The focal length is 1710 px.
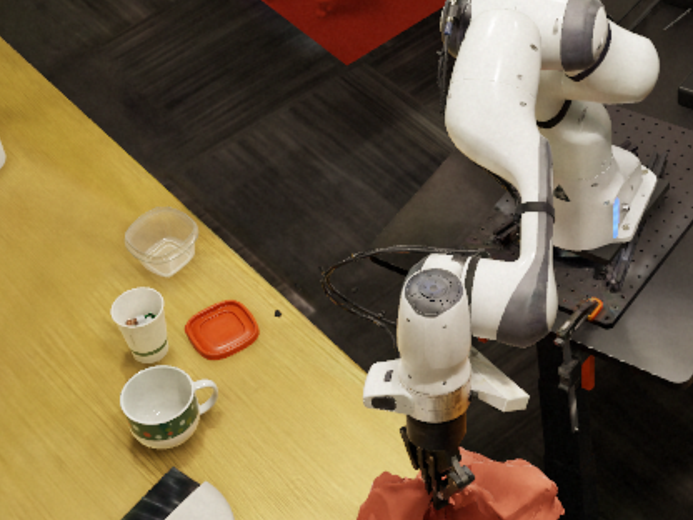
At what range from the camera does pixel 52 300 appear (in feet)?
9.815

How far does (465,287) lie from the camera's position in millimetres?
2063

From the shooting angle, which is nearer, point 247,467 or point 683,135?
point 247,467

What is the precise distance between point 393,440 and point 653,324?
1.465 ft

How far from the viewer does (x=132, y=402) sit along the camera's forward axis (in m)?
2.741

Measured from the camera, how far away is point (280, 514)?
261.1 centimetres

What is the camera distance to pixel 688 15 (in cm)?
320.8

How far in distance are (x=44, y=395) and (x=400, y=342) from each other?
3.268 feet

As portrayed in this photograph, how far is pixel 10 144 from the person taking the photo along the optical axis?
3.300 meters

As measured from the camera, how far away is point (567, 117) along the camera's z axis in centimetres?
261.9

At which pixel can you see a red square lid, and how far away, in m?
(217, 327), 2.889 m

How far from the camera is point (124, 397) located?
8.882 ft

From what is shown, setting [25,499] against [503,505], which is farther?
[25,499]

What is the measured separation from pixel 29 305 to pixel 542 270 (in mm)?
1222

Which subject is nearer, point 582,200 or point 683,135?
point 582,200

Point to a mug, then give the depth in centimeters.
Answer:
(165,420), 265.3 centimeters

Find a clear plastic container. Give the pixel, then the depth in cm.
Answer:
[170, 227], 303.4 cm

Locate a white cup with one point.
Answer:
[144,350]

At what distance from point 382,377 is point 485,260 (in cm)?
19.1

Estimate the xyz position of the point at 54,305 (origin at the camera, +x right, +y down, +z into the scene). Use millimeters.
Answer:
(-512, 80, 2983)

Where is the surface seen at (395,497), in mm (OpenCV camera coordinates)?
(64, 311, 2237)
